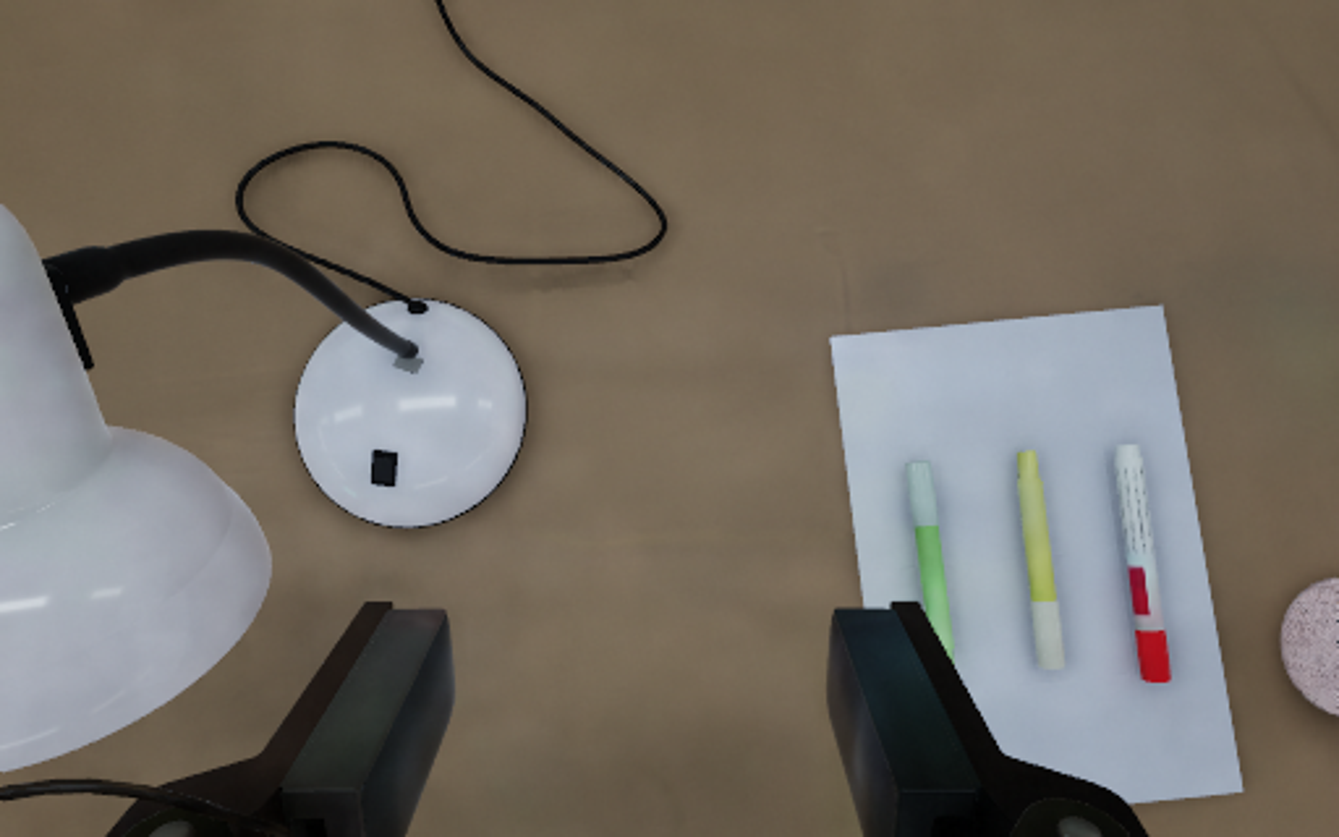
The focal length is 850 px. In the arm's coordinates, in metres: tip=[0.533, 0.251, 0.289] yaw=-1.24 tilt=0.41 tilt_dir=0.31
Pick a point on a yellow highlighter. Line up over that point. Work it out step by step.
Yellow highlighter: pixel (1036, 558)
Where the gripper would land: (655, 549)
Offset right in the picture ≈ 0.228 m
Offset up in the picture ≈ -0.004 m
Picture right, in the arm's axes = (cos(yaw), sin(yaw)) = (cos(-1.24), sin(-1.24)) = (0.325, -0.946)
Picture up, in the arm's axes = (-sin(yaw), cos(yaw)) = (0.946, 0.325)
Move = offset right × picture right + offset up × picture up = 0.228 × (0.325, -0.946) + (-0.004) × (0.946, 0.325) = (0.070, -0.217) m
Goal = tip + move = (0.533, 0.251) + (0.070, -0.217) = (0.603, 0.034) m
Distance to move = √(0.070² + (-0.217)²) = 0.228 m
Lined up already (within 0.02 m)? 0.228 ≥ 0.02, so no
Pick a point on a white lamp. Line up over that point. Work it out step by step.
White lamp: pixel (132, 581)
Where the gripper would land: (655, 549)
Offset right in the picture ≈ -0.129 m
Offset up in the picture ≈ 0.003 m
Picture right, in the arm's axes = (cos(yaw), sin(yaw)) = (cos(-1.24), sin(-1.24)) = (0.325, -0.946)
Picture up, in the arm's axes = (-sin(yaw), cos(yaw)) = (0.946, 0.325)
Move = offset right × picture right + offset up × picture up = -0.129 × (0.325, -0.946) + 0.003 × (0.946, 0.325) = (-0.039, 0.123) m
Goal = tip + move = (0.533, 0.251) + (-0.039, 0.123) = (0.494, 0.374) m
Distance to move = √((-0.039)² + 0.123²) = 0.129 m
Lined up already (within 0.02 m)? 0.129 ≥ 0.02, so no
